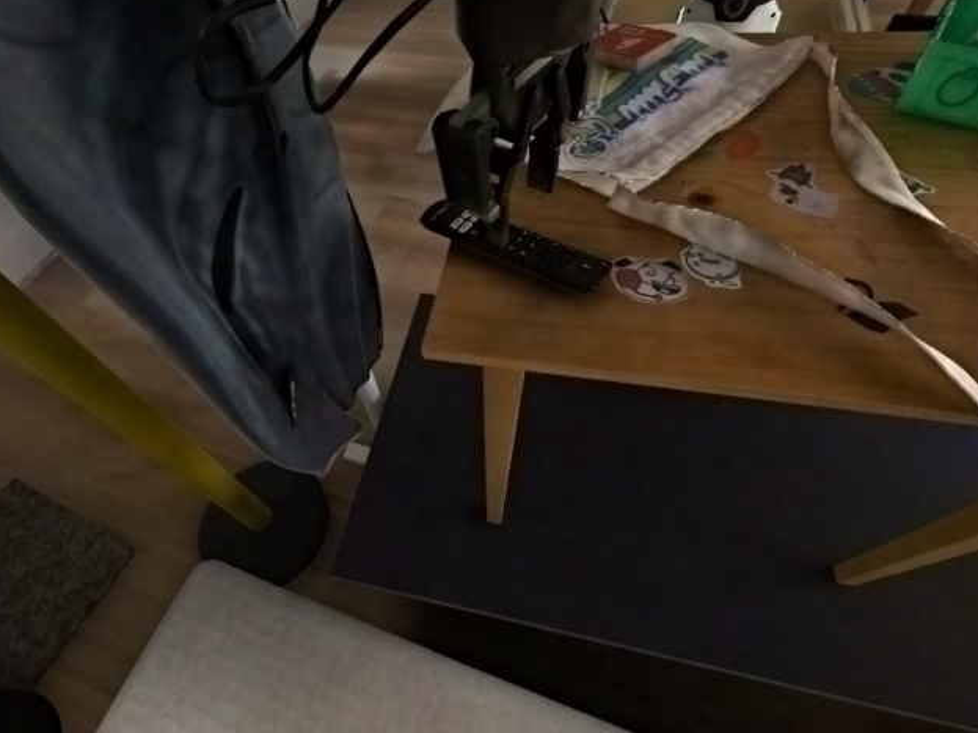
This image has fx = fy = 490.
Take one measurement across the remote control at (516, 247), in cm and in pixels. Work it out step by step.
True span ≈ 15.7 cm
Edges: (424, 212), (604, 281)
Span in pixels = √((604 - 424)² + (281 - 212)²) = 193 px
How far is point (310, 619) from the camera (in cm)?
72.9
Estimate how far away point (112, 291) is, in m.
0.314
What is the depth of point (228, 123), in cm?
34.3
